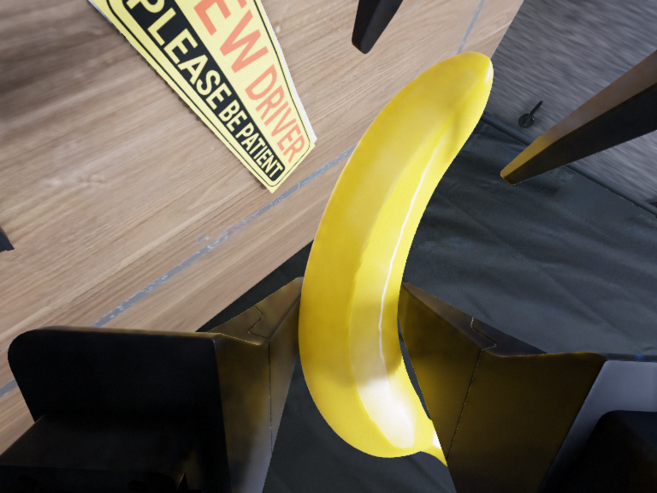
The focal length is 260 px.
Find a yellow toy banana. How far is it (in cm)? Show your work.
Pixel: (405, 142)
Edge pixels: (365, 452), (409, 83)
Size in pixels = sqrt((409 - 365)**2 + (452 - 83)**2) = 372 px
Physical size ~ 12.7 cm
Distance from the camera = focal length * physical size / size in pixels = 260 * 12.7 / 372 = 8.9 cm
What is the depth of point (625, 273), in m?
0.698
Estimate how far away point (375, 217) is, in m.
0.081
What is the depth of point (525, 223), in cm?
76.2
